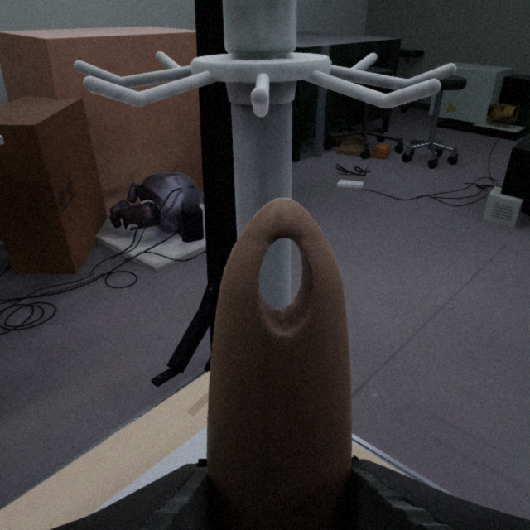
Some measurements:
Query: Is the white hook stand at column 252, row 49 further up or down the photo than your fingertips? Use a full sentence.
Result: In the photo, the white hook stand at column 252, row 49 appears further up.
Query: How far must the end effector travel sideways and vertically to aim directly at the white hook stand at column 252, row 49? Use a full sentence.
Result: Aligning the claw with the white hook stand in the tool frame takes 0.6 centimeters to the left and 9.2 centimeters up.
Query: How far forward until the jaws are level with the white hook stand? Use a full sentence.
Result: Depth-wise, along the approach, the white hook stand lies in front of the fingers by 6.3 centimeters.
